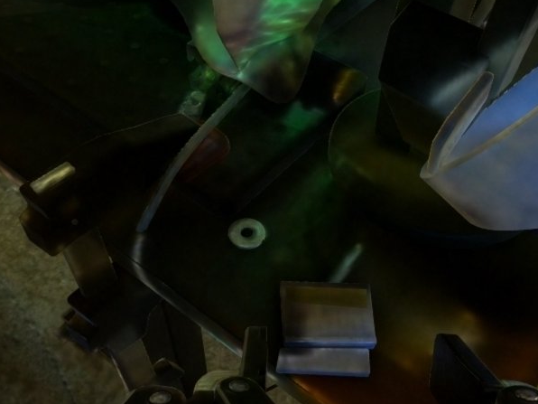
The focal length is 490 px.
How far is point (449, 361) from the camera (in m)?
0.148
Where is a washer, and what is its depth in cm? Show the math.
Position in the image: (255, 239)
Endpoints: (228, 233), (265, 233)
Span in the image = 265 − 228 = 37 px
Real span ≈ 1.8 cm
Depth = focal length × real span / span in the image = 490 × 1.8 / 37 = 23.8 cm
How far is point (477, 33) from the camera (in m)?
0.161
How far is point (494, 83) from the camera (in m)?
0.162
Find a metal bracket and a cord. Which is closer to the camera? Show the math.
Metal bracket: at (327, 340), depth ≈ 20.7 cm
Cord: at (156, 199), depth ≈ 24.1 cm
Compare the depths: 20.7 < 24.1
Closer: metal bracket
